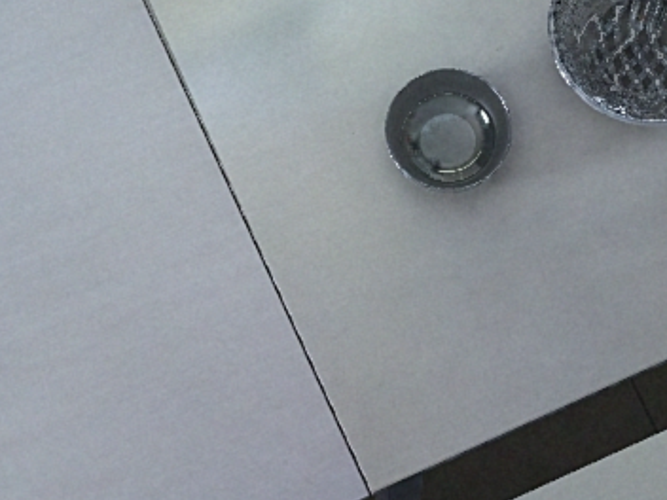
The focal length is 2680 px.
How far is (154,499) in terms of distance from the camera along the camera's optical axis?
283.9 cm

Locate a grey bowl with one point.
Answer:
[431,142]

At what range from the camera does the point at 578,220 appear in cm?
288.1

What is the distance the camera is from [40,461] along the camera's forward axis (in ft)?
9.351

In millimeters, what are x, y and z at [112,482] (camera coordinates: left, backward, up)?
(234, -2844, -246)

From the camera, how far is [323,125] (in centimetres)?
290.9

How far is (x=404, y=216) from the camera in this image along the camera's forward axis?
2886 millimetres

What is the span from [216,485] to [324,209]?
31.9 cm

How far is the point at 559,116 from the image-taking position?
2.905 m

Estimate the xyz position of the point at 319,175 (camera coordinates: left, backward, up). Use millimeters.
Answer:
(15, -2898, 81)

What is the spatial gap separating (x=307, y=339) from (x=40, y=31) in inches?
18.00

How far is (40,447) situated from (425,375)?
417mm

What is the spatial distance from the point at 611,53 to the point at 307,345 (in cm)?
45.6

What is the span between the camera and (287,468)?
284.2cm

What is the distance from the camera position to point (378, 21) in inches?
115.43
